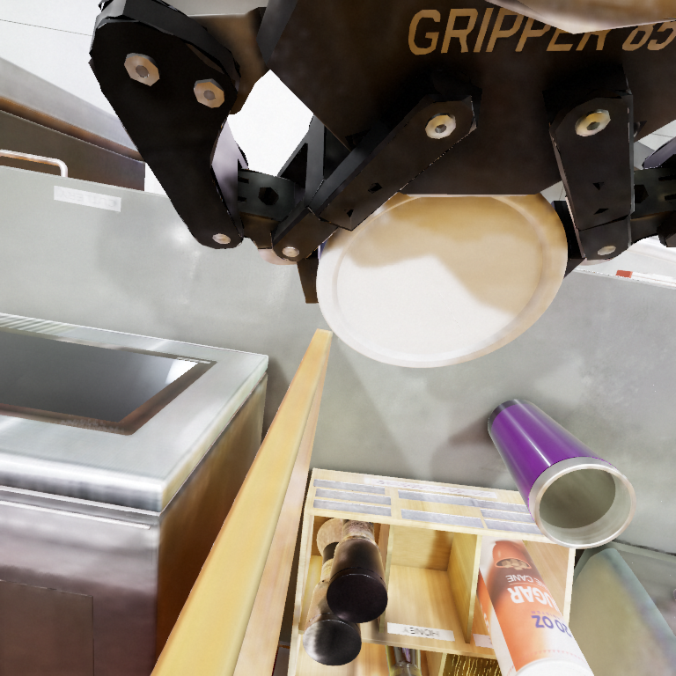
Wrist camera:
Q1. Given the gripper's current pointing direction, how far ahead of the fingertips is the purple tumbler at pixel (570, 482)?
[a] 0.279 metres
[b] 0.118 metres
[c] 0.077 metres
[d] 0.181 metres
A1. [a] 0.279 metres

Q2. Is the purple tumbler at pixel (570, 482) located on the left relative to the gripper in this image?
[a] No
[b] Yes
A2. [a] No

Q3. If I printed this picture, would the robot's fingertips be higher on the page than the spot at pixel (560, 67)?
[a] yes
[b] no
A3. [b] no

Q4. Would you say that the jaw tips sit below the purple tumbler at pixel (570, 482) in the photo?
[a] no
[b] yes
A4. [a] no

